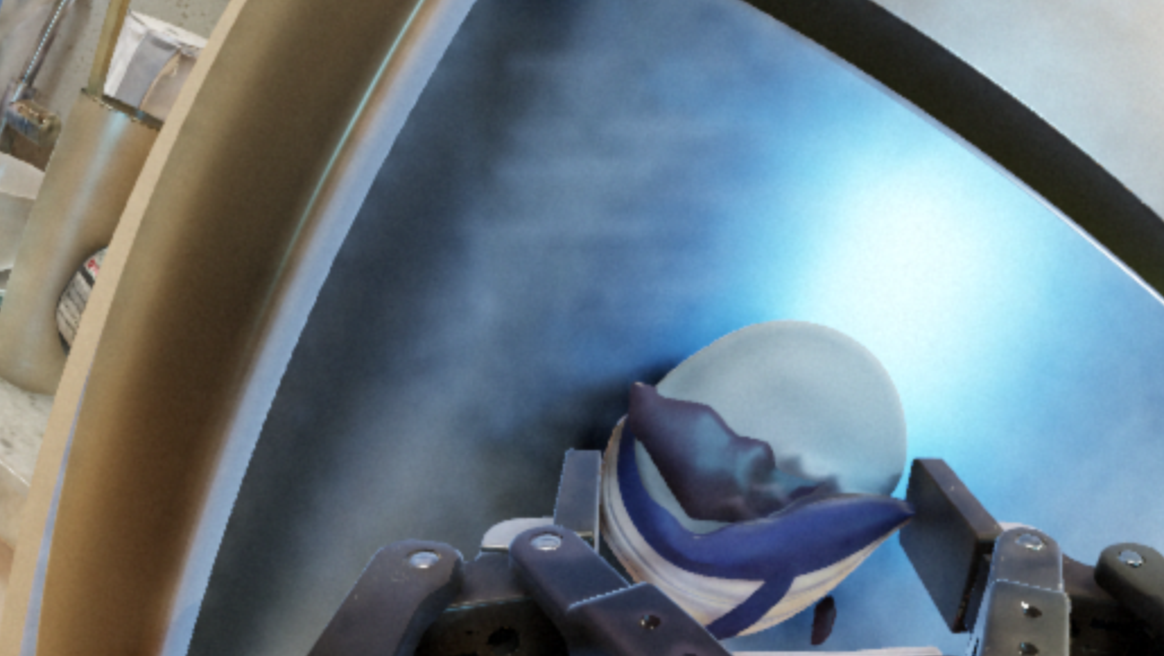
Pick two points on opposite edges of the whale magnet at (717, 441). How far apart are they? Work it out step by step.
Physical size ≈ 6.2 cm
Endpoints: (630, 382), (874, 549)
Apparent size = sqrt((874 - 630)^2 + (549 - 382)^2) = 296 px
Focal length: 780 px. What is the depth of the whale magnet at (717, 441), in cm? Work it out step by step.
Depth = focal length * physical size / apparent size = 780 * 6.2 / 296 = 16.3 cm
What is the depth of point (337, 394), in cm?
17.3
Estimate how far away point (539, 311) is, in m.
0.17
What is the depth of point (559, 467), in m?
0.18
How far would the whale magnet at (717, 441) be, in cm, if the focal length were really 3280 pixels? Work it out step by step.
Depth = focal length * physical size / apparent size = 3280 * 6.2 / 296 = 68.7 cm
